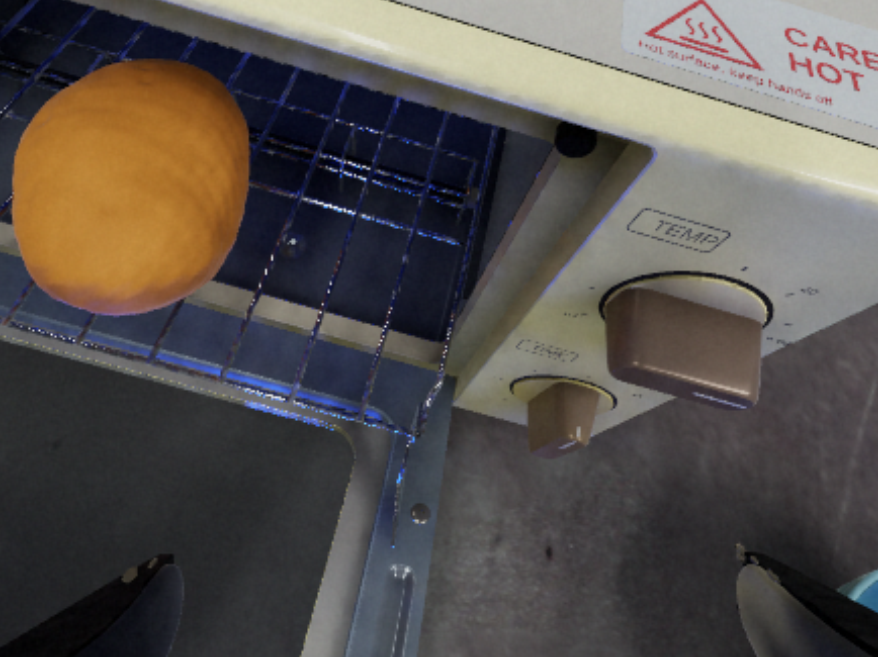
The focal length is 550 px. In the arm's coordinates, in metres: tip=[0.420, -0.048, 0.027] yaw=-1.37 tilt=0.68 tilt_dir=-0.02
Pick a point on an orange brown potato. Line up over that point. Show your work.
Orange brown potato: at (130, 134)
Spot straight below the gripper: (391, 581)
Offset right in the picture ≈ -0.083 m
Offset up in the picture ≈ 0.105 m
Picture right, in the arm's axes = (cos(yaw), sin(yaw)) = (cos(-1.37), sin(-1.37)) = (0.199, -0.980)
Picture up, in the arm's axes = (-sin(yaw), cos(yaw)) = (0.980, 0.199)
Move = offset right · picture right + offset up · picture up = -0.083 · (0.199, -0.980) + 0.105 · (0.980, 0.199) = (0.086, 0.102) m
New position = tip + move = (0.420, -0.048) + (0.086, 0.102) = (0.506, 0.054) m
Length of the move = √(0.086² + 0.102²) = 0.133 m
Lined up before moving (within 0.02 m)? 0.133 ≥ 0.02, so no
